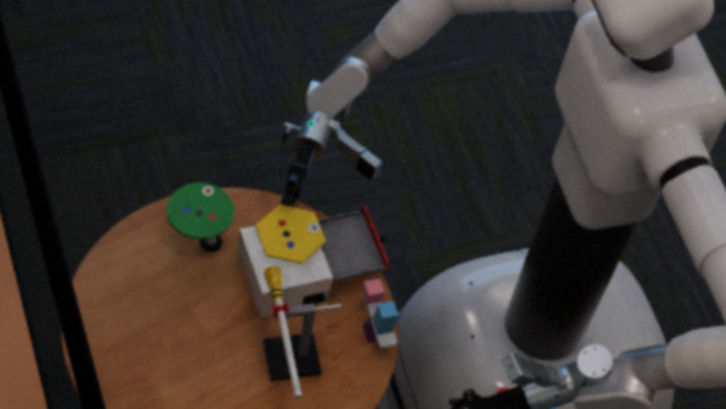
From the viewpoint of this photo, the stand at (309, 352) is 2.48 m away.
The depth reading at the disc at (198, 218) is 2.53 m.
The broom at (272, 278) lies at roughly 2.35 m from the camera.
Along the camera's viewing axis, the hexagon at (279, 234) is 2.53 m out.
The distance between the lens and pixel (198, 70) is 3.84 m.
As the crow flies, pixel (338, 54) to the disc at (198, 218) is 1.50 m.
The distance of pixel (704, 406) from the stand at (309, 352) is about 1.35 m.
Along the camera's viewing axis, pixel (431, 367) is 2.98 m out.
